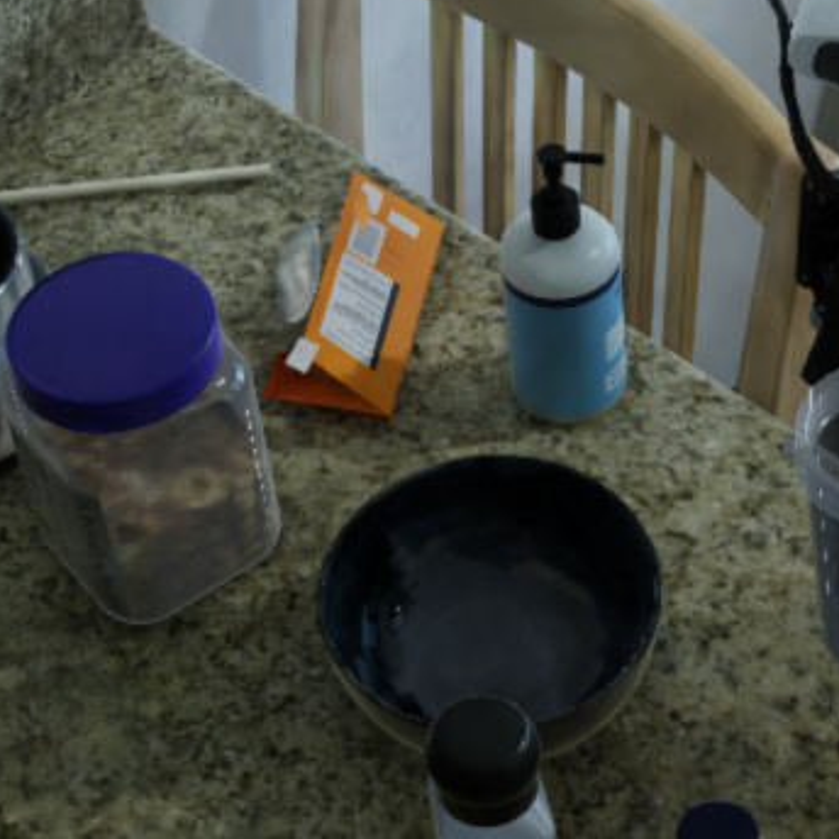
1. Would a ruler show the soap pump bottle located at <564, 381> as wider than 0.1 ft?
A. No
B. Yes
B.
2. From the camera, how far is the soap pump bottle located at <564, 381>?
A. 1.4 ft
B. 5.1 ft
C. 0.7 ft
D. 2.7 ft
B.
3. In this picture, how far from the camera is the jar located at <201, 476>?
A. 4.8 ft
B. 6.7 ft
A.
